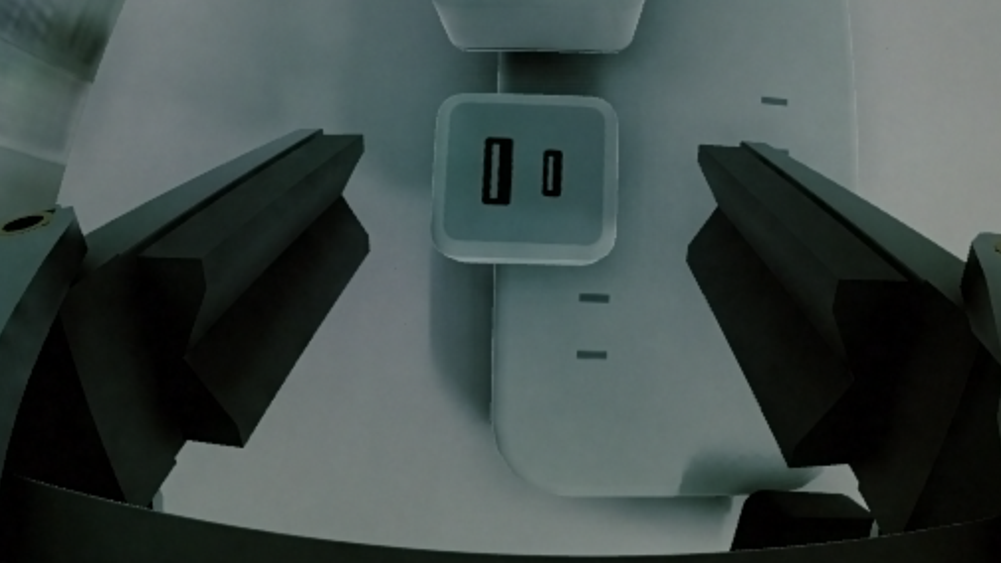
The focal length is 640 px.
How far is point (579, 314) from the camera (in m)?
0.14
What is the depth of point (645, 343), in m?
0.14
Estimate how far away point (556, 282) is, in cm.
14.0
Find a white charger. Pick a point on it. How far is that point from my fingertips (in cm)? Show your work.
Where the fingertips would meet: pixel (529, 190), depth ~ 11.0 cm
White charger: pixel (502, 207), depth ~ 11.5 cm
Forward = object depth - fingertip depth = 11.5 - 11.0 = 0.5 cm
Right of the fingertips ~ -0.5 cm
Down from the fingertips ~ 0.2 cm
Total distance = sqrt(forward**2 + right**2 + down**2) = sqrt(0.5**2 + (-0.5)**2 + 0.2**2) = 0.7 cm
